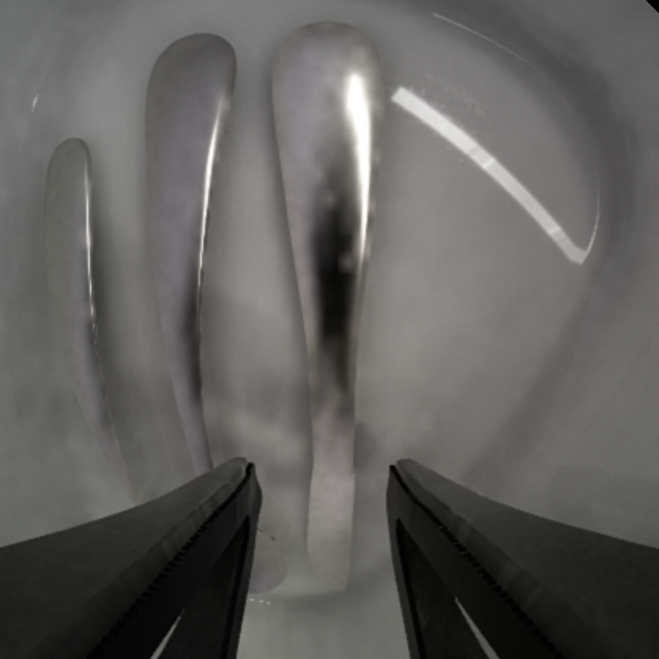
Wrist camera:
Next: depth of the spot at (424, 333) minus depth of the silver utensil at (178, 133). 2 centimeters
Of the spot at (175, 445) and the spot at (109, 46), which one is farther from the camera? the spot at (175, 445)
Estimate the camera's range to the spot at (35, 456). 7 centimeters
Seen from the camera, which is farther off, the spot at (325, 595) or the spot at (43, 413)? the spot at (325, 595)
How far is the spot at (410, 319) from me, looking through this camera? 6 centimeters
